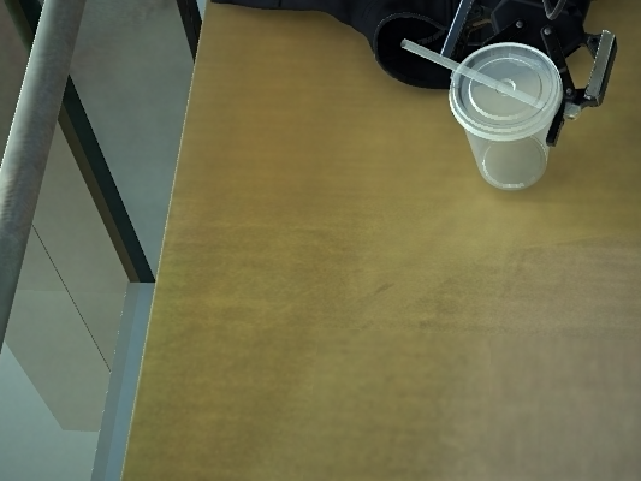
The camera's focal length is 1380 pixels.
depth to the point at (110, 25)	5.1 feet
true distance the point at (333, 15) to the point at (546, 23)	0.8 feet
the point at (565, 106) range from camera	3.9 feet
